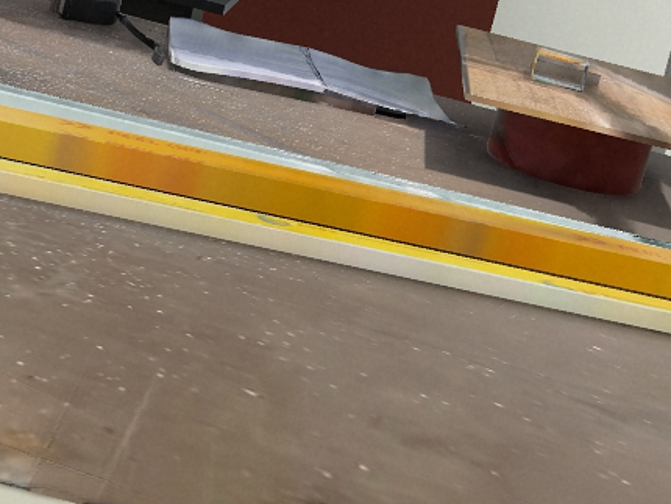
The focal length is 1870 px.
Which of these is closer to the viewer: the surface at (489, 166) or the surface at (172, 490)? The surface at (172, 490) is nearer.
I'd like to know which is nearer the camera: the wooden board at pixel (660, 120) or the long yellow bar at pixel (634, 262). The long yellow bar is closest.
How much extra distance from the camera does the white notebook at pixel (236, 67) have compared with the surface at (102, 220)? About 1.8 feet.
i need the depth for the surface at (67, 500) I'd say 2.7 feet.
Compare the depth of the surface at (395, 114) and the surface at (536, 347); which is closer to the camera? The surface at (536, 347), by the look of it.
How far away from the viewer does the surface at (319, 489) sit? I'd estimate 2.9 feet.
